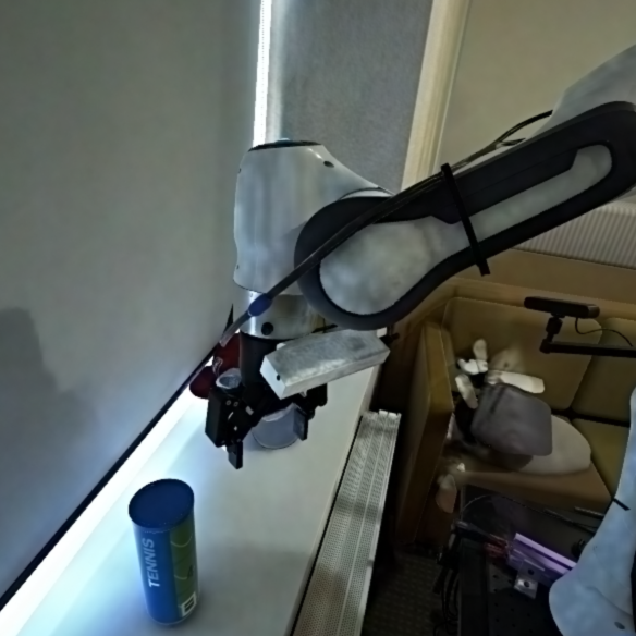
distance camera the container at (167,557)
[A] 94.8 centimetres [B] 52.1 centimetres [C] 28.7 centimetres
[B] 52.1 centimetres
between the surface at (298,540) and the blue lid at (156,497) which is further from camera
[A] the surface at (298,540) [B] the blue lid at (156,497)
[A] the surface at (298,540)
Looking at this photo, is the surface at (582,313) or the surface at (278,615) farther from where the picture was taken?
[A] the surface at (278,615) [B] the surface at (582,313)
[B] the surface at (582,313)
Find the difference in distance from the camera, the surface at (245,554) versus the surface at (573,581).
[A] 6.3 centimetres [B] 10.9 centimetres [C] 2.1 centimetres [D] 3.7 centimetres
[B] 10.9 centimetres
